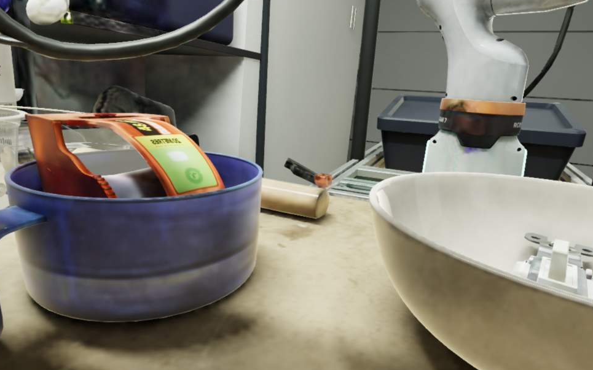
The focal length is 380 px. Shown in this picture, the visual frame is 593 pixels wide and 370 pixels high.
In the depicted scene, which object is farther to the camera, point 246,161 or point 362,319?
point 246,161

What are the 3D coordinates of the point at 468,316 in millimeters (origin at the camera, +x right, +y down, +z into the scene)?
(43, 33, 94)

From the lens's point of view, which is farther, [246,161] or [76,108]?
[76,108]

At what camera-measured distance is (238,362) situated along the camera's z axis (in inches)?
4.91

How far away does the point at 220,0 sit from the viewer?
4.520 feet

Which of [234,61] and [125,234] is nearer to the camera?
[125,234]

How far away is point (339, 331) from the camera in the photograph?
14.5 centimetres

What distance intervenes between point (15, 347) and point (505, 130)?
59.9cm

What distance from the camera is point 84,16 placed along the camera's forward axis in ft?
2.952

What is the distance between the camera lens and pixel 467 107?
1.829 feet

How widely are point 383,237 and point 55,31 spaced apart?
1.271m

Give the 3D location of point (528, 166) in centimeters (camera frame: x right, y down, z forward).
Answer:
(51.5, -4.1, 83.9)

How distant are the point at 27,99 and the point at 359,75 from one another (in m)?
0.727

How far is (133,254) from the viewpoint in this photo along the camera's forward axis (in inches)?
5.17

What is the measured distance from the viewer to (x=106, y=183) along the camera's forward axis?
0.476 feet

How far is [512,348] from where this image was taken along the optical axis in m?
0.088

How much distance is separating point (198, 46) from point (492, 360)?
4.459 ft
